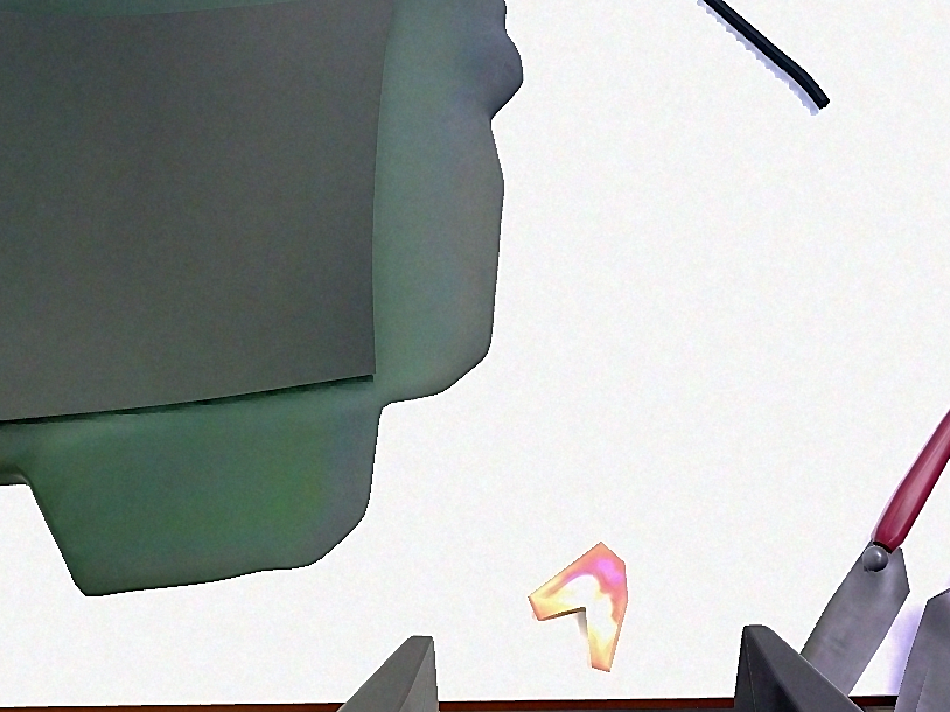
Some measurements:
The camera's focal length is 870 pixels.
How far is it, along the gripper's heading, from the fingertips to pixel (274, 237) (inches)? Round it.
4 inches

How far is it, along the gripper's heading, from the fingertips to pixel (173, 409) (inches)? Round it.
3 inches

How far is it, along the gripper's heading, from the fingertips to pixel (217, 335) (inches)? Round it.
3 inches

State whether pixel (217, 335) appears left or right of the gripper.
left

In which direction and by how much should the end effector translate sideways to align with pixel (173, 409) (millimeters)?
left 83 millimeters

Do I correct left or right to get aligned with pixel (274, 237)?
left

